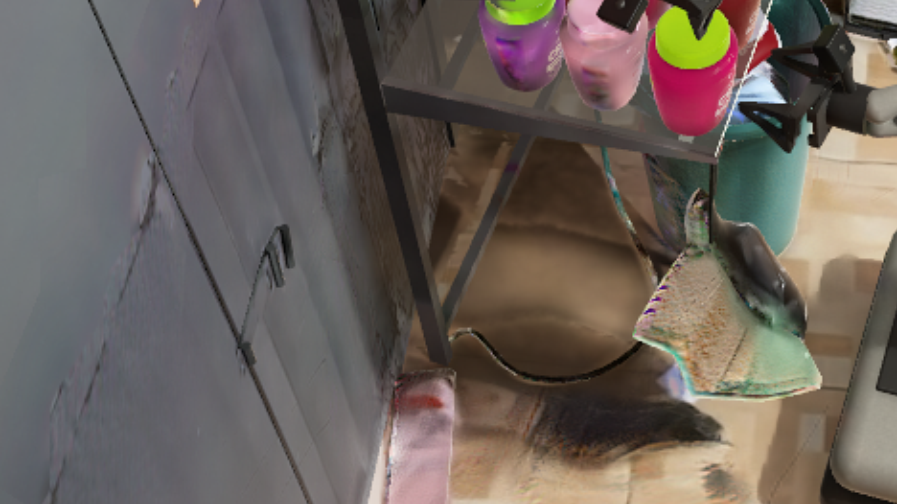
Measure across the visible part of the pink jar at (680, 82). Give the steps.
Physical size ≈ 9.9 cm
Edge pixels: (651, 85), (733, 79)
Size in the image = √((733 - 651)² + (85 - 79)²) = 82 px
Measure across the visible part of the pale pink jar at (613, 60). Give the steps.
Physical size ≈ 9.7 cm
Edge pixels: (565, 62), (643, 60)
Size in the image = √((643 - 565)² + (62 - 60)²) = 78 px
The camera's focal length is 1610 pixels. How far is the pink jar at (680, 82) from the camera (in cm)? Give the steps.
Depth = focal length × physical size / size in the image = 1610 × 9.9 / 82 = 194.4 cm
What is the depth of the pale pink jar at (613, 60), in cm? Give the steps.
Depth = focal length × physical size / size in the image = 1610 × 9.7 / 78 = 200.2 cm
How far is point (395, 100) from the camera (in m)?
2.13
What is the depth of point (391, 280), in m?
2.57
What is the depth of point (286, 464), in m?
2.06
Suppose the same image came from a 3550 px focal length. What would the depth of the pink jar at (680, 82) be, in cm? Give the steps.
Depth = focal length × physical size / size in the image = 3550 × 9.9 / 82 = 428.6 cm
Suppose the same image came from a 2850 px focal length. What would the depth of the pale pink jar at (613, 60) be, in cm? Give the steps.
Depth = focal length × physical size / size in the image = 2850 × 9.7 / 78 = 354.4 cm
